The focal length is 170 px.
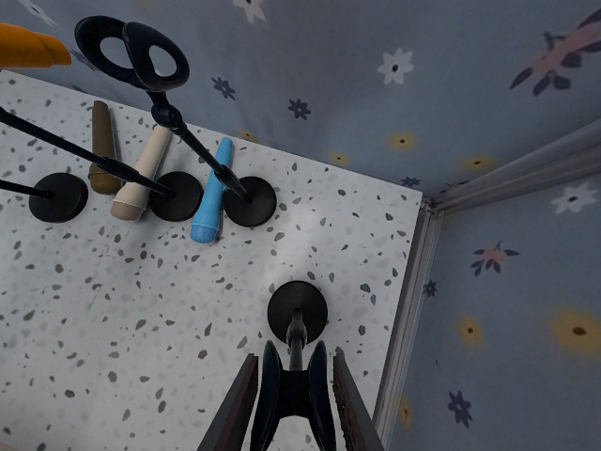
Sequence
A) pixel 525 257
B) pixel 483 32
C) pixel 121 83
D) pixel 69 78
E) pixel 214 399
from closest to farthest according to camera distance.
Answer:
pixel 483 32
pixel 525 257
pixel 214 399
pixel 121 83
pixel 69 78

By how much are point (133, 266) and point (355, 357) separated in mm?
486

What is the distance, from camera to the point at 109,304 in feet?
1.162

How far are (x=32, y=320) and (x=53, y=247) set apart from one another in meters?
0.146

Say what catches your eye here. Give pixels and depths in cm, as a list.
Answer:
- black stand [294,396]: 9.9 cm
- brown microphone [99,147]: 36.9 cm
- cream microphone [122,208]: 33.9 cm
- orange microphone [32,46]: 15.9 cm
- blue microphone [212,194]: 35.1 cm

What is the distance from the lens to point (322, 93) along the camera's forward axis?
0.245 m

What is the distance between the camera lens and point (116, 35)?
4.38 inches

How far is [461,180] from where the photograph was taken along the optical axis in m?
0.324

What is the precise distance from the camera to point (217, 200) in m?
0.356

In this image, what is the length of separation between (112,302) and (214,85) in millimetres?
461

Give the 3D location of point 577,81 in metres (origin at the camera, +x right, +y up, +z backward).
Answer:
(0.251, 0.131, -0.159)

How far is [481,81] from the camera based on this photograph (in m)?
0.179

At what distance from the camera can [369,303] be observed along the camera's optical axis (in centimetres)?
35.2

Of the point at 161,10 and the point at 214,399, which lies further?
the point at 214,399

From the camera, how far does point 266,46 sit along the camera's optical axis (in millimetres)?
210

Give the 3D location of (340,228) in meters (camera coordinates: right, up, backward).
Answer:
(0.086, -0.007, -0.377)

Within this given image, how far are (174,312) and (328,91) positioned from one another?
1.559 ft

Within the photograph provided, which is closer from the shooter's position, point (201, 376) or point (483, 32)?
point (483, 32)
